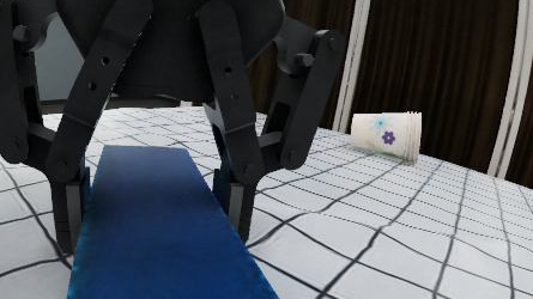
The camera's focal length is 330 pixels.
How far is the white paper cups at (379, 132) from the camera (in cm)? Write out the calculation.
Physical size ~ 5.7 cm
Edges: (377, 154), (381, 113)
Size in pixels = sqrt((381 - 377)**2 + (154 - 113)**2) = 41 px
Depth = focal length * physical size / size in pixels = 330 * 5.7 / 41 = 45.9 cm
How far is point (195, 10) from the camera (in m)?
0.099
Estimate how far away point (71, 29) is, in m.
0.087
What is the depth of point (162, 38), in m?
0.099
